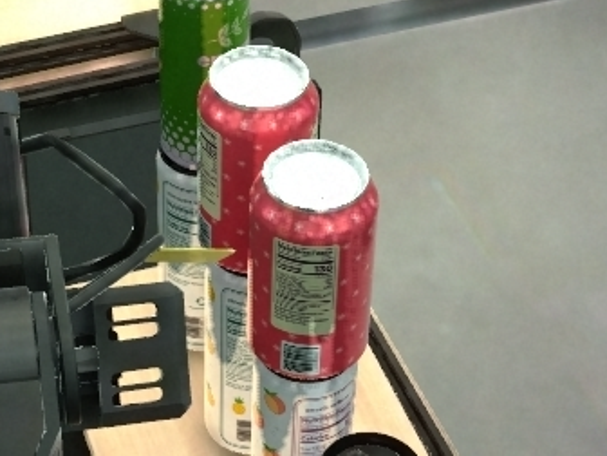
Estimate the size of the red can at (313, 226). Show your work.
True span ≈ 12.8 cm
Endpoints: (308, 378), (316, 139)
Span in pixels = √((316 − 308)² + (378 − 139)²) = 239 px
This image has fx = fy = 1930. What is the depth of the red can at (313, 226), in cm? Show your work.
Distance from the camera = focal length × true span / span in pixels = 1930 × 12.8 / 239 = 103.4 cm
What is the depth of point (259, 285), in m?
1.00
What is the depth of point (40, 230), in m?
1.42
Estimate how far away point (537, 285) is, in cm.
256.7
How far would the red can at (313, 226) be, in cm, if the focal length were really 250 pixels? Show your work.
Distance from the camera = focal length × true span / span in pixels = 250 × 12.8 / 239 = 13.4 cm
